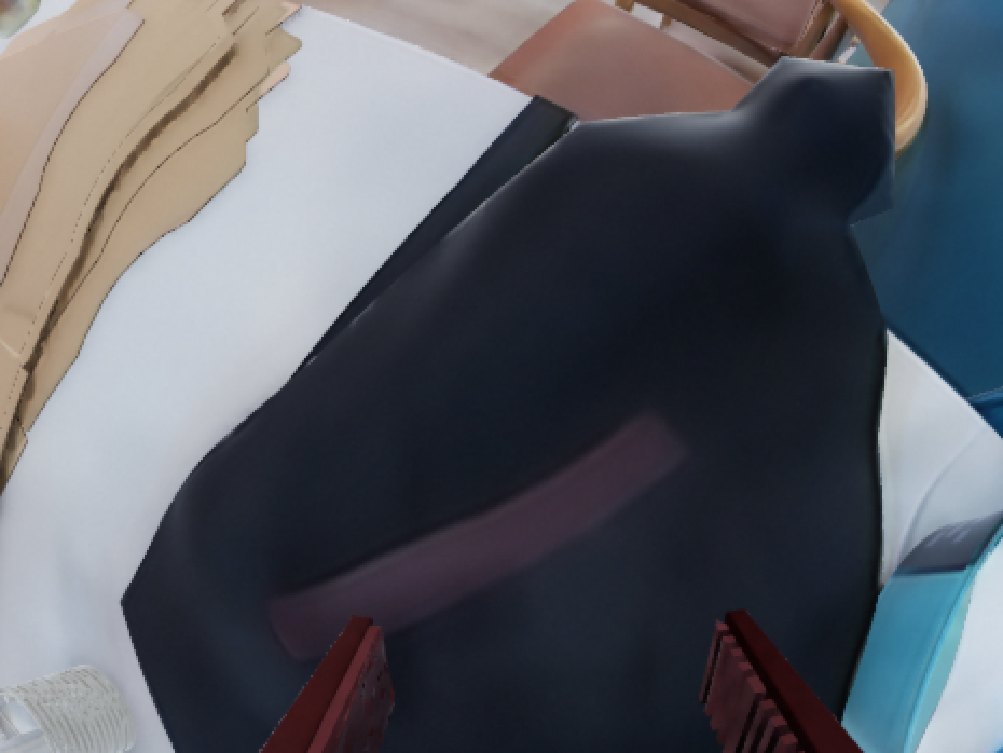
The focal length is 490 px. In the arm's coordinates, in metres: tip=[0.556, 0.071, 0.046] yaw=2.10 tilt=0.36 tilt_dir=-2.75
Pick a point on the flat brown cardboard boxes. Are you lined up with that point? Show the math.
Flat brown cardboard boxes: at (52, 214)
Where the gripper would land: (535, 613)
Offset right in the picture ≈ -0.260 m
Offset up in the picture ≈ 0.151 m
Picture right, in the arm's axes = (cos(yaw), sin(yaw)) = (cos(2.10), sin(2.10)) = (-0.505, 0.863)
Picture up, in the arm's axes = (-sin(yaw), cos(yaw)) = (-0.863, -0.505)
Move = offset right · picture right + offset up · picture up = -0.260 · (-0.505, 0.863) + 0.151 · (-0.863, -0.505) = (0.001, -0.301) m
New position = tip + move = (0.556, 0.071) + (0.001, -0.301) = (0.557, -0.230) m
Distance to move = √(0.001² + (-0.301)²) = 0.301 m
Lined up (within 0.02 m)? 0.301 ≥ 0.02, so no
